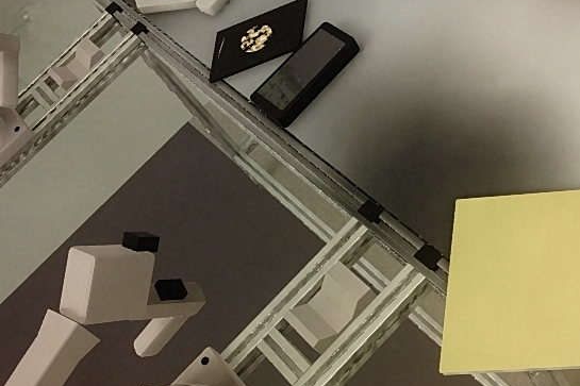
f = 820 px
[request] Please tell me how long the black rectangular slab at (328, 45) is. I need it in centimeters.
[reply] 15.9
[request] From the dark booklet at (259, 33), how far is the black rectangular slab at (328, 45)? I need it in centimeters.
[reply] 14.9
